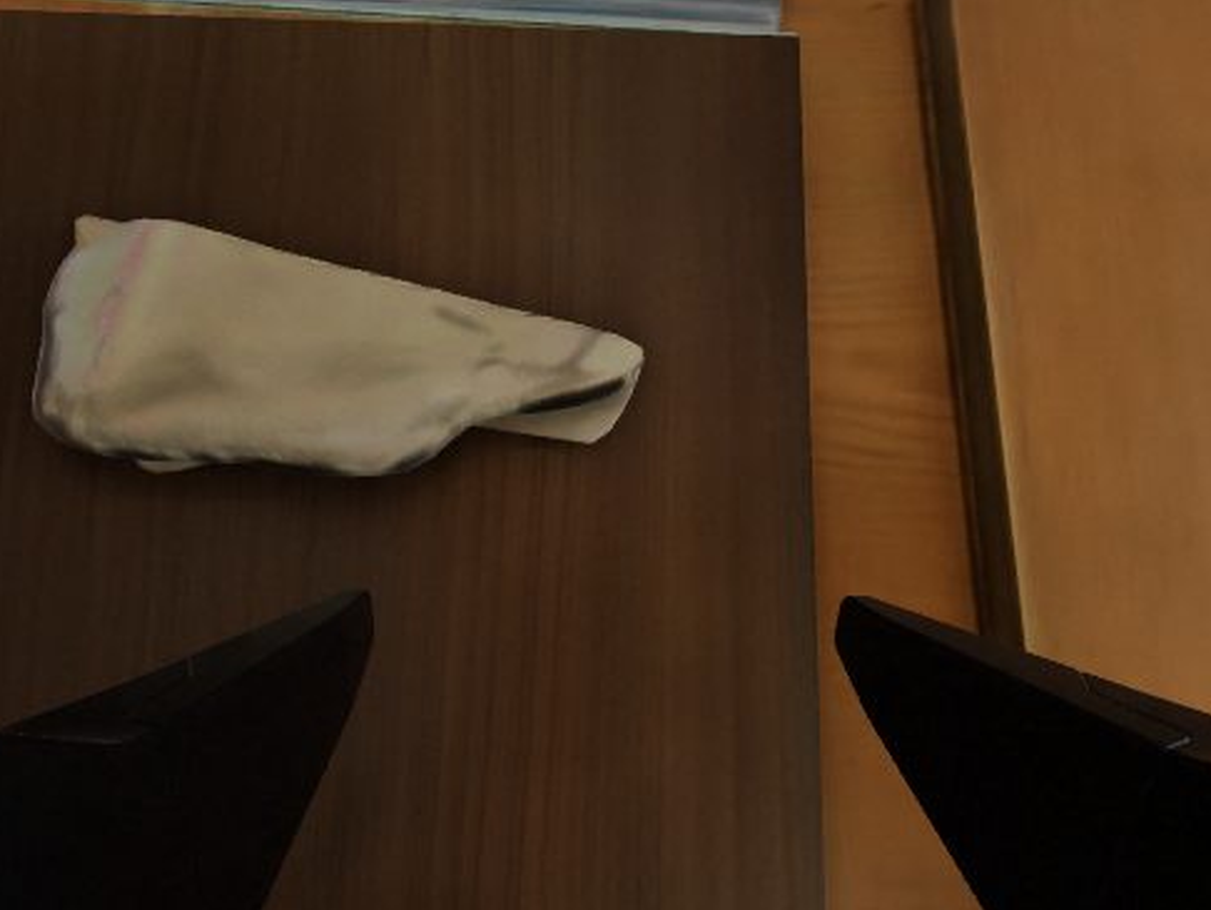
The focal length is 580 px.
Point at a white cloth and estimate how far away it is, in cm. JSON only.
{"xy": [148, 350], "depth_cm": 18.4}
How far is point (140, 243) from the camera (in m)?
0.193
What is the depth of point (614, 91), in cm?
22.7
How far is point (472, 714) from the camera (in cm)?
20.0
